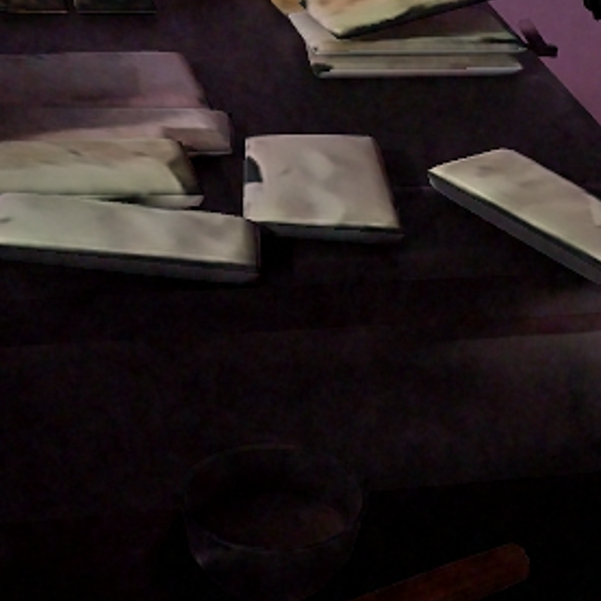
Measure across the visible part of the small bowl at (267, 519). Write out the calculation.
Real span ≈ 9.7 cm
Edge pixels: (184, 523), (359, 523)
Apparent span = 359 − 184 = 175 px
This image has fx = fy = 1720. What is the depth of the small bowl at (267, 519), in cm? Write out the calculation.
Distance from the camera = focal length × real span / apparent span = 1720 × 9.7 / 175 = 95.3 cm
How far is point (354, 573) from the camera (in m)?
1.013
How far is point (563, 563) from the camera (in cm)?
104.2
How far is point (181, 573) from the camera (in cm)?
99.7
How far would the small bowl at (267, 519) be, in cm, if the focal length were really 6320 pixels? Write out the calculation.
Distance from the camera = focal length × real span / apparent span = 6320 × 9.7 / 175 = 350.3 cm
